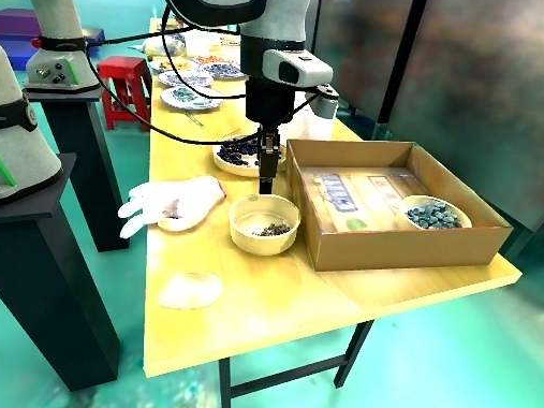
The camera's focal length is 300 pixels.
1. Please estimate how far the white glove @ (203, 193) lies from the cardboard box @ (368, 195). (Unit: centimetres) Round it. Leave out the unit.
34
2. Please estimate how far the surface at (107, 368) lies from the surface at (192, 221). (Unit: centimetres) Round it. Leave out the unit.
72
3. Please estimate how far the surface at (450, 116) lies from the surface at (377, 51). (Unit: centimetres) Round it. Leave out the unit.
70
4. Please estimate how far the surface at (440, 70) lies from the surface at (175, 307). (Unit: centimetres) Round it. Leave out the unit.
173
